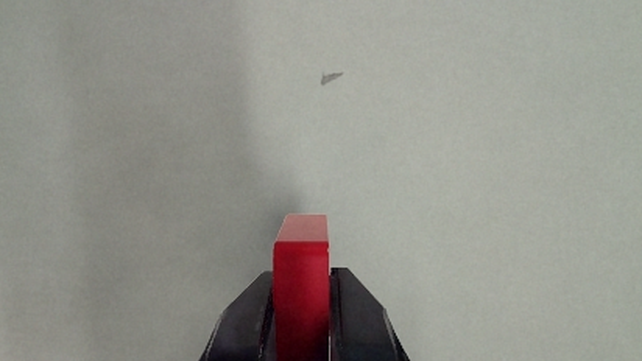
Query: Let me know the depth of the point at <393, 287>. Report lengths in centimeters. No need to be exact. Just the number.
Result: 14
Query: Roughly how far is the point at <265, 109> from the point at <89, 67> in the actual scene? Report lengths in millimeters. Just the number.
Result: 52
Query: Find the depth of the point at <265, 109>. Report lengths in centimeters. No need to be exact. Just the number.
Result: 14
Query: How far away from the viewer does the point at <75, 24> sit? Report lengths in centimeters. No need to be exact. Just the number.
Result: 13
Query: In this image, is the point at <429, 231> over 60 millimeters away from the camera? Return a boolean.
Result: True
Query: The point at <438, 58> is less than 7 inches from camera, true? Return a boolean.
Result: True
